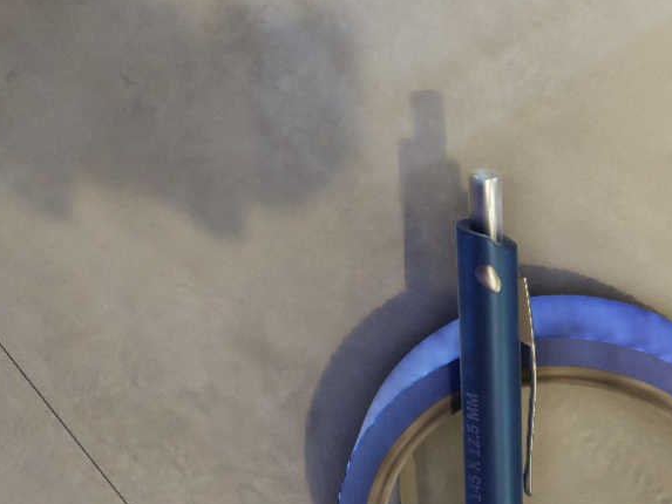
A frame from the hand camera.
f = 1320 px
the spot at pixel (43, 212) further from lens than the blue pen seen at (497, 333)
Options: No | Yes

Yes

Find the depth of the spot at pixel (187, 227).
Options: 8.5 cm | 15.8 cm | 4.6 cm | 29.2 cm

29.2 cm

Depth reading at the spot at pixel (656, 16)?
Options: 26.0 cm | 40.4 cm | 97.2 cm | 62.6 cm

26.0 cm

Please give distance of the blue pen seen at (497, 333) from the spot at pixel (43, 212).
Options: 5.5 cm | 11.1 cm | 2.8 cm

11.1 cm

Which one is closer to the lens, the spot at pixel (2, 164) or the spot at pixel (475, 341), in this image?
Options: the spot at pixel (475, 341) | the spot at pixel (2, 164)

the spot at pixel (475, 341)

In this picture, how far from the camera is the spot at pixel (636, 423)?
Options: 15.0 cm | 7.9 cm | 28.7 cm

28.7 cm

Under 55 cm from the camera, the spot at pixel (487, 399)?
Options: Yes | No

Yes

